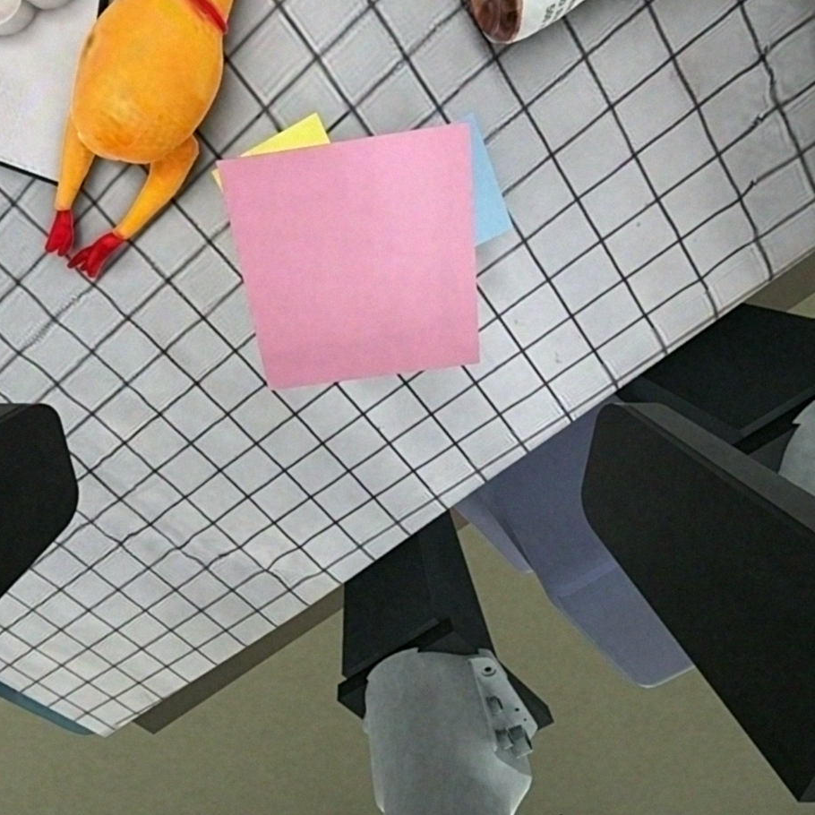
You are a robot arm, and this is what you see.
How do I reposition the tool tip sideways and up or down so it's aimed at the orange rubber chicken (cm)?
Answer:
Left by 11.3 cm, up by 10.7 cm
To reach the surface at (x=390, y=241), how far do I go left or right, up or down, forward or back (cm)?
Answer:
Right by 1.4 cm, up by 3.0 cm, forward by 6.1 cm
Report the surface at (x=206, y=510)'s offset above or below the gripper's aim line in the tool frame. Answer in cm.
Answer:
Down by 24.0 cm
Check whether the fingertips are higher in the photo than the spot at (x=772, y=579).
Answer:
Yes
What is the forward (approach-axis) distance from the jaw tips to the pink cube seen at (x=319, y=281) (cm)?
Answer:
6.1 cm
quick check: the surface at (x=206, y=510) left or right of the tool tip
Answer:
Left
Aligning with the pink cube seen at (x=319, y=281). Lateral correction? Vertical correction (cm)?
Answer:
Left by 0.7 cm, up by 1.8 cm
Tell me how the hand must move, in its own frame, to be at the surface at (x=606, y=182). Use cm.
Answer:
Right by 19.4 cm, up by 6.2 cm, forward by 27.1 cm
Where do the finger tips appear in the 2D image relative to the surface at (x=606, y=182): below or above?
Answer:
Below
